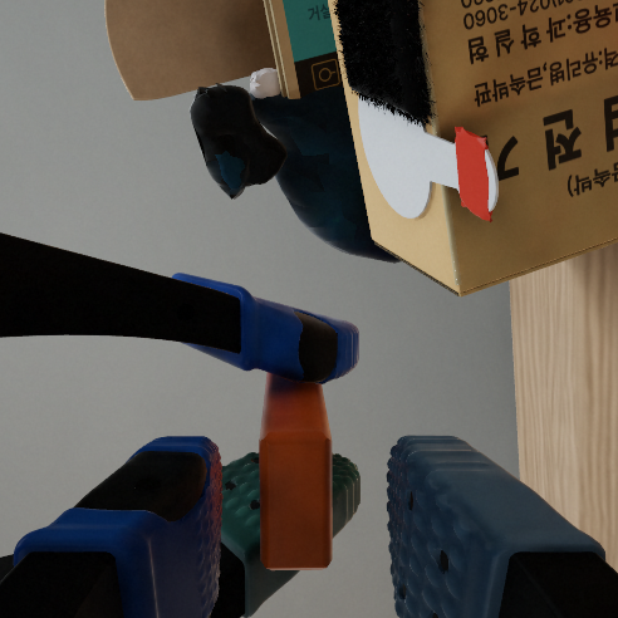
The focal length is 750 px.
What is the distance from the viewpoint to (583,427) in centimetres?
45.5

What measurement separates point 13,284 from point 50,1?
993mm

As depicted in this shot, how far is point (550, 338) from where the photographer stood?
456 mm

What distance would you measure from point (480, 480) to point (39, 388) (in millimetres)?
765

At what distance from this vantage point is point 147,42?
1.570ft

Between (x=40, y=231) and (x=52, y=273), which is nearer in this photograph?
(x=52, y=273)

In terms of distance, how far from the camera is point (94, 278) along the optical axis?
102mm

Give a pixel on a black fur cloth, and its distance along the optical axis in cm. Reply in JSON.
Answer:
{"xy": [379, 62], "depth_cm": 28.8}

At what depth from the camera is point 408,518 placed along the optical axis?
92 millimetres

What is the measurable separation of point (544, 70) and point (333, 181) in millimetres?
188

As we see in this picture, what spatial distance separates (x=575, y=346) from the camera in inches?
17.04

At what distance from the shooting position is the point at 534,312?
464mm

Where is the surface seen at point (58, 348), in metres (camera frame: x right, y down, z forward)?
(-0.270, 0.042, 0.802)

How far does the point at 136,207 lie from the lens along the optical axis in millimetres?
868

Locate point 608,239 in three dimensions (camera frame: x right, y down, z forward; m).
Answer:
(0.131, -0.031, 0.330)

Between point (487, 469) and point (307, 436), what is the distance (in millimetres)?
26

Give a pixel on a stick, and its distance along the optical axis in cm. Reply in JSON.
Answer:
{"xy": [303, 425], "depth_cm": 10.6}

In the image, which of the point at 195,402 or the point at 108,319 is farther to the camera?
the point at 195,402

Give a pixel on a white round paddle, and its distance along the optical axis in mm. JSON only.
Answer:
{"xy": [408, 194], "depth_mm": 324}
